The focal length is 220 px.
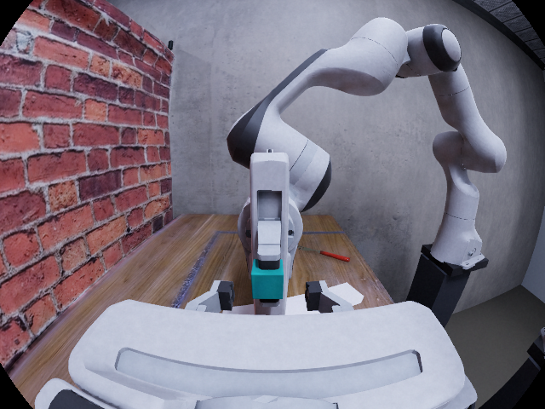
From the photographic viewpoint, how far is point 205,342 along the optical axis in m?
0.086

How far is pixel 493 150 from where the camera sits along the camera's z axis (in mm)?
328

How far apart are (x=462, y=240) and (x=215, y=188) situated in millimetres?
1006

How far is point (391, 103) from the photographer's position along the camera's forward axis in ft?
2.889

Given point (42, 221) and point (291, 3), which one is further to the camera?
point (291, 3)

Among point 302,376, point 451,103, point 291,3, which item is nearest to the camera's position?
point 302,376

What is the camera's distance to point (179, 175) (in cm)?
99.4

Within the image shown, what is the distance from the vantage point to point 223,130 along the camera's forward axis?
941 mm

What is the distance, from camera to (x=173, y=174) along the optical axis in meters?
0.993

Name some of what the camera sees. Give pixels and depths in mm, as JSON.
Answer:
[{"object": "teal block", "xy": [262, 285], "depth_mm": 161}]

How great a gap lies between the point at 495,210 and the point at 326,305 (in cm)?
179.0

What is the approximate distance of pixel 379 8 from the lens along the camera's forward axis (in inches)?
29.14

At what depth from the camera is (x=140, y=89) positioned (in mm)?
619

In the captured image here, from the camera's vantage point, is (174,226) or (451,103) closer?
(451,103)

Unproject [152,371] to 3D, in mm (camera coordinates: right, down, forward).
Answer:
(-53, 74, 66)

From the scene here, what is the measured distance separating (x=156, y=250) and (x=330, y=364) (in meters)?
0.696

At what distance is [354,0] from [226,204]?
1.314m

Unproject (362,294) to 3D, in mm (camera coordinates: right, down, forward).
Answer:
(206, 206, 440)
